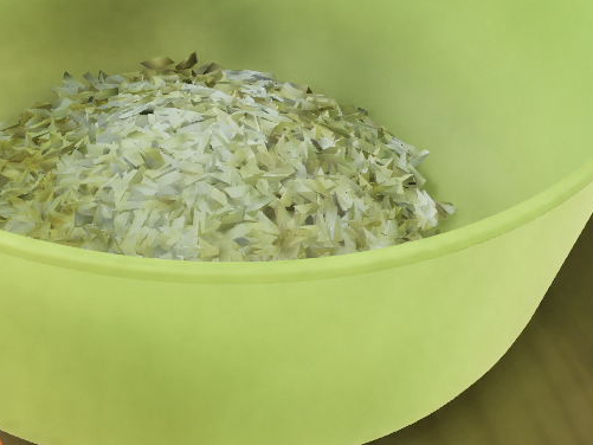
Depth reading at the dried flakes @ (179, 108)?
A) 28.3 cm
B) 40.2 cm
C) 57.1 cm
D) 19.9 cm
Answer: B
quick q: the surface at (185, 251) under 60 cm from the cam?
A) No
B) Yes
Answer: B
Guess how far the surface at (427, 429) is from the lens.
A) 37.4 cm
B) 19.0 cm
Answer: A
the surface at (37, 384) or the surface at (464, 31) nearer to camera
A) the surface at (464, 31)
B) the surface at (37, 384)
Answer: B
